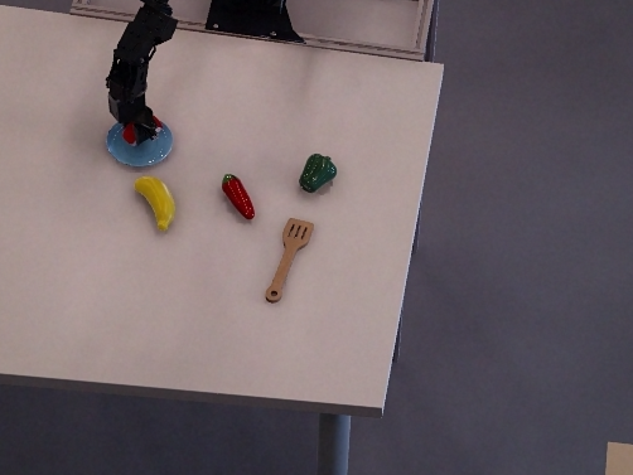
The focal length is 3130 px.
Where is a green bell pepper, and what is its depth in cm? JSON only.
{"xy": [317, 165], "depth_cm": 435.2}
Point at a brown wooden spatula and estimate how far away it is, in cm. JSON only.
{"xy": [284, 265], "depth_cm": 428.2}
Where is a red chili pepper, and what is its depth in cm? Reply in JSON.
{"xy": [238, 202], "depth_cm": 433.2}
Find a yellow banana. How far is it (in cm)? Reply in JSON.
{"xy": [156, 189], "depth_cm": 433.3}
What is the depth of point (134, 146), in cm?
442.1
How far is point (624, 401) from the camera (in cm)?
505.2
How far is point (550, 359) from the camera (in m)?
5.104
